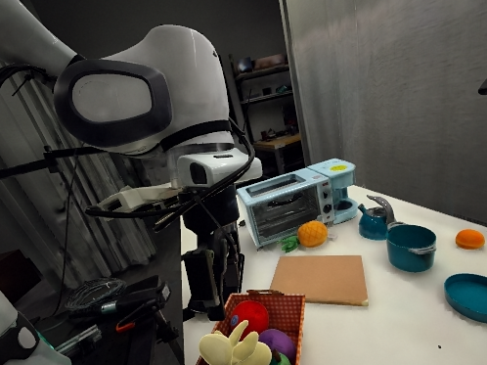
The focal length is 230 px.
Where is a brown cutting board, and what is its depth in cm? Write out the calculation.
Position in the image: (329, 277)
Opposite edges: (271, 280), (364, 280)
Apparent size = 364 - 271 = 93 px
Physical size ~ 25.0 cm
Depth = focal length * physical size / apparent size = 230 * 25.0 / 93 = 61.8 cm
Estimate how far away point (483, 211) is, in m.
1.092
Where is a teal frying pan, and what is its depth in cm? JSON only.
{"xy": [477, 306], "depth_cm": 48.4}
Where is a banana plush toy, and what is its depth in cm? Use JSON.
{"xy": [256, 359], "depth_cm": 38.6}
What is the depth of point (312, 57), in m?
1.824
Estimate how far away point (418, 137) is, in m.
1.245
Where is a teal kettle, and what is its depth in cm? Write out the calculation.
Position in the image: (379, 229)
Opposite edges: (361, 217), (394, 217)
Apparent size = 394 - 361 = 33 px
Physical size ~ 10.2 cm
Depth = focal length * physical size / apparent size = 230 * 10.2 / 33 = 71.1 cm
